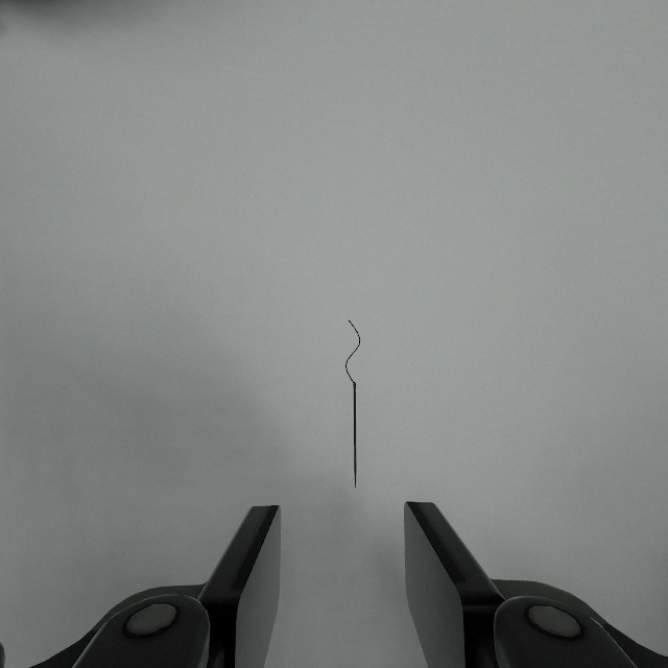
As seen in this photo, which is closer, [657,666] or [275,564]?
[657,666]

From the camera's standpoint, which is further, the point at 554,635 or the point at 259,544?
the point at 259,544

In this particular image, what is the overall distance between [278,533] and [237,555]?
22 millimetres

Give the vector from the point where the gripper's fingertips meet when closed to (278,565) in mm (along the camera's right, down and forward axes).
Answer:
(-14, 1, -4)

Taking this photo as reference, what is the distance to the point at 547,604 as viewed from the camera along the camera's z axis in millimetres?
41

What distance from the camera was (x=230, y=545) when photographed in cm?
6.1

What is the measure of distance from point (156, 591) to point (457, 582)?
44 millimetres

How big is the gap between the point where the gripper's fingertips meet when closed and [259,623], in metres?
0.027

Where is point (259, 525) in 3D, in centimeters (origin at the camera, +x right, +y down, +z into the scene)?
(-1.5, 3.7, 6.8)

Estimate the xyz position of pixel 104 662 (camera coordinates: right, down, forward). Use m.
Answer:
(-0.021, 0.030, 0.032)

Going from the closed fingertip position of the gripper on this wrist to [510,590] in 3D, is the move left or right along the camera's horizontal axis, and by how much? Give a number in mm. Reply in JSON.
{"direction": "right", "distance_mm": 24}

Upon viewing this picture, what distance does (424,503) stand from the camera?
0.078 metres

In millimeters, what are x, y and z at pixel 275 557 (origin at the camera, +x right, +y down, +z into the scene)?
(-12, 47, 73)

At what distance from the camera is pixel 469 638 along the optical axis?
0.144 feet

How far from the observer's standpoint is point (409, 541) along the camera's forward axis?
75mm

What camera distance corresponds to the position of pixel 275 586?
7.3 centimetres

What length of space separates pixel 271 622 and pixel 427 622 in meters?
0.031

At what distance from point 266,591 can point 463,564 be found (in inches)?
1.42

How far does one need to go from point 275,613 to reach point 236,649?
3.4cm

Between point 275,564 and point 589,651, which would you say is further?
point 275,564

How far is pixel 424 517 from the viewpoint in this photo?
2.76 inches

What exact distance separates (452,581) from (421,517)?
2.2cm

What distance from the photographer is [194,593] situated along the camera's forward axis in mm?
52

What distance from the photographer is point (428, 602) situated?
0.198 feet
